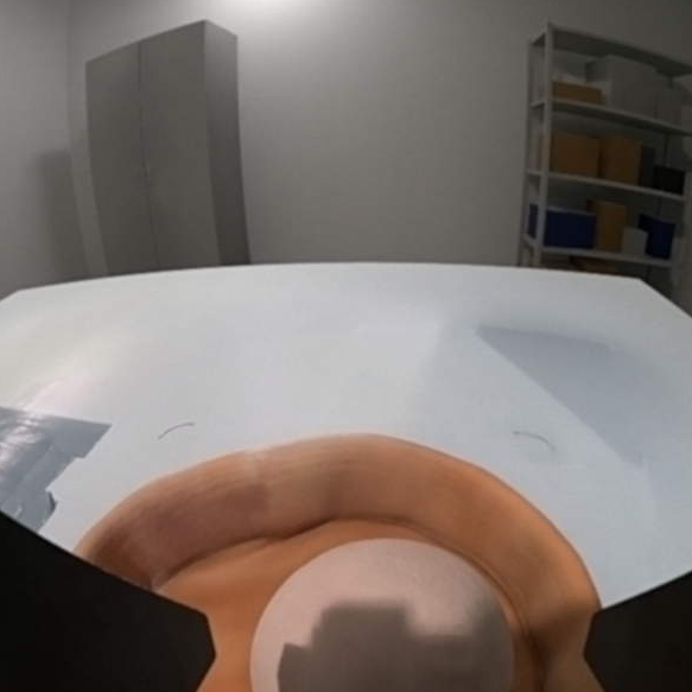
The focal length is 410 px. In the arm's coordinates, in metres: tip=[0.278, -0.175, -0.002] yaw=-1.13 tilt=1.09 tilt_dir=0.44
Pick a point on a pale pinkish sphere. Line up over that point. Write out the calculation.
Pale pinkish sphere: at (397, 670)
Where the gripper would land: (399, 686)
Error right in the image ≈ -0.001 m
Error up in the image ≈ 0.004 m
Image right, in the arm's axes = (cos(yaw), sin(yaw)) = (cos(-1.13), sin(-1.13)) = (0.427, -0.904)
Image up, in the arm's axes = (-sin(yaw), cos(yaw)) = (0.904, 0.427)
Move = error right × image right + error up × image up = -0.001 × (0.427, -0.904) + 0.004 × (0.904, 0.427) = (0.003, 0.003) m
Goal = tip + move = (0.278, -0.175) + (0.003, 0.003) = (0.281, -0.172) m
Length of the move = √(0.003² + 0.003²) = 0.004 m
Lined up already (within 0.02 m)? 0.004 < 0.02, so yes
